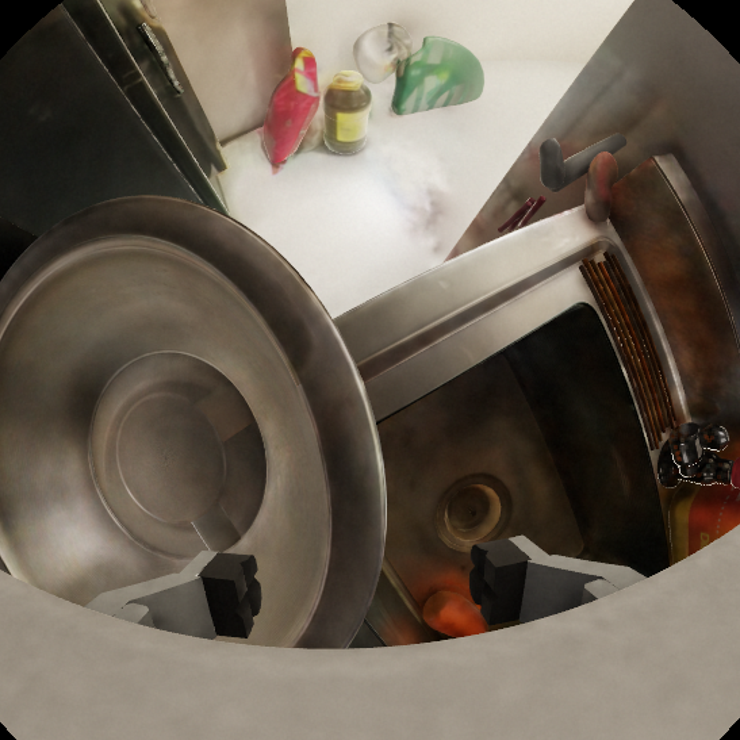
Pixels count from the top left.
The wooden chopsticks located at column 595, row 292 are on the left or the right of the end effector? Right
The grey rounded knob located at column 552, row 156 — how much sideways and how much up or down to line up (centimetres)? 16.7 cm right, 25.7 cm up
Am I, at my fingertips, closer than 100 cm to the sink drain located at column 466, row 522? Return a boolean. True
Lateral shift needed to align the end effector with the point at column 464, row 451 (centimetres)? 14.2 cm right
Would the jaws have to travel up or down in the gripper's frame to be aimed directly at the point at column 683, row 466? Down
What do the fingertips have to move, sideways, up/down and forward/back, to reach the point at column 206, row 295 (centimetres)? 8.3 cm left, 10.3 cm up, 8.4 cm forward
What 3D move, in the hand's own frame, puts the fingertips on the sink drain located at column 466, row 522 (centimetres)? 15.9 cm right, 13.5 cm down, 36.9 cm forward
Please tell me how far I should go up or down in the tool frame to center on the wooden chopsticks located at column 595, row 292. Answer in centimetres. 14.0 cm up
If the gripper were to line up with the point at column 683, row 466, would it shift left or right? Right
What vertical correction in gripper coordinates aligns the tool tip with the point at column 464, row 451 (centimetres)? 2.3 cm down
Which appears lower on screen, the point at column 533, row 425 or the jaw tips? The jaw tips
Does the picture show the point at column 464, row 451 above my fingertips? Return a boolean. True
